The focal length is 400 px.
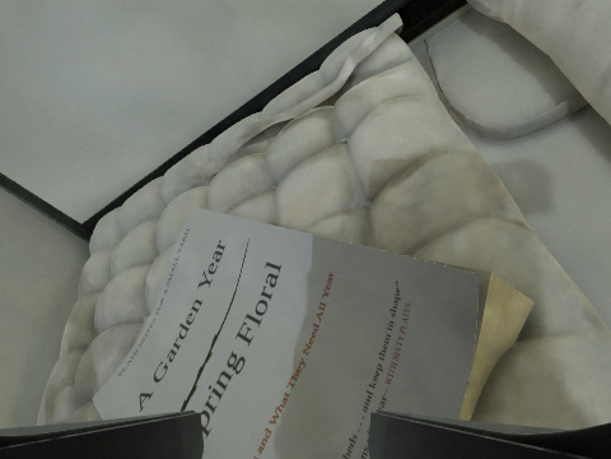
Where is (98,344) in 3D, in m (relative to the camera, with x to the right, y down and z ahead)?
(-0.165, 0.092, 0.318)

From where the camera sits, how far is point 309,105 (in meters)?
0.327

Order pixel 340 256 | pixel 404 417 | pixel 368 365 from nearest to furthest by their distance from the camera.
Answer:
pixel 404 417
pixel 368 365
pixel 340 256

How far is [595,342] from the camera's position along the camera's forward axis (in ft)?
0.452

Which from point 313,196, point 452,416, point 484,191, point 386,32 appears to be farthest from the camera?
point 386,32

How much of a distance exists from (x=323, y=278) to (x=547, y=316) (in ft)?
0.284

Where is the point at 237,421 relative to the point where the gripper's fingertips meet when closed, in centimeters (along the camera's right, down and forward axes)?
(-2.5, 3.7, 8.1)

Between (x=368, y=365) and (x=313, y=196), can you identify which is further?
(x=313, y=196)

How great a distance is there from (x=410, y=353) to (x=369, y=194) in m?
0.137

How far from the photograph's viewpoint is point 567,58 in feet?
0.781

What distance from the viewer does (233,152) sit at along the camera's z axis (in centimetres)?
37.7

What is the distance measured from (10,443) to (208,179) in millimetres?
377

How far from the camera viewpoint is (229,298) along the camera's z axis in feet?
0.733

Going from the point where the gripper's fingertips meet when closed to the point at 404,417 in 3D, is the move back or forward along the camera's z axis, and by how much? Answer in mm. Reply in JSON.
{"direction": "back", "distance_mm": 25}

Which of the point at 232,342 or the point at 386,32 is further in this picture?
the point at 386,32

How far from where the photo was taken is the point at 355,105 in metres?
0.302

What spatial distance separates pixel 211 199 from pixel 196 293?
126 mm

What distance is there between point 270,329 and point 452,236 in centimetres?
9.7

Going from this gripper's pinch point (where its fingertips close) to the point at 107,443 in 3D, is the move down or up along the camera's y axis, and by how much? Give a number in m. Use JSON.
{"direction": "up", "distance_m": 0.021}

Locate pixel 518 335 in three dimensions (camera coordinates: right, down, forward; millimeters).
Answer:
(77, 38, 147)

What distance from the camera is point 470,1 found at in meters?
0.345

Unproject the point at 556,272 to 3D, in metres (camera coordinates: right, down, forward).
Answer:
(0.101, 0.017, 0.164)

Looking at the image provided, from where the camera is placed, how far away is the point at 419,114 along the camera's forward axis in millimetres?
260

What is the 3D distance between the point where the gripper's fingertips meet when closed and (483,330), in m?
0.070

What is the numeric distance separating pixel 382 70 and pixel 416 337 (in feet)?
0.857

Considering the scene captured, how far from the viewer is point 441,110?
0.880 ft
